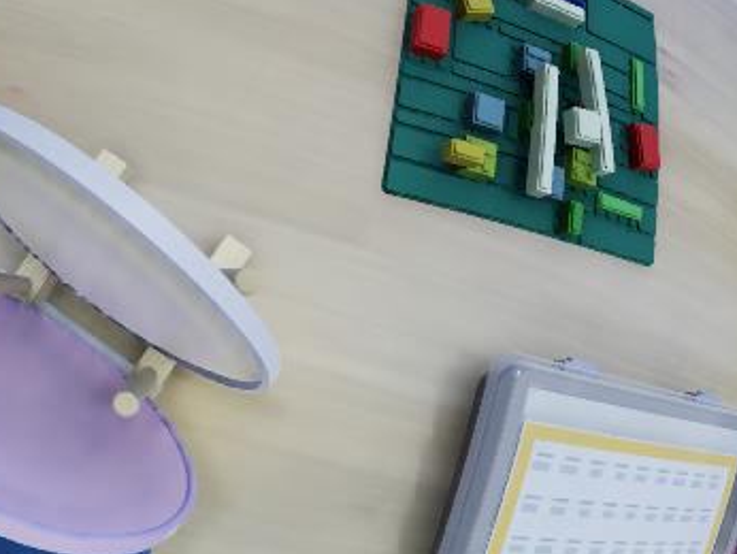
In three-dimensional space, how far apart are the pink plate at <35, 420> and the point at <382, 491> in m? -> 0.155 m
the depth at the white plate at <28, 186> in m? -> 0.105 m
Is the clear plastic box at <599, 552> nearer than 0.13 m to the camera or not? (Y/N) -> N
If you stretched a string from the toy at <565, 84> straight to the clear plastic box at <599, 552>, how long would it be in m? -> 0.227 m
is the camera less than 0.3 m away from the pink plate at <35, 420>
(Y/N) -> Y
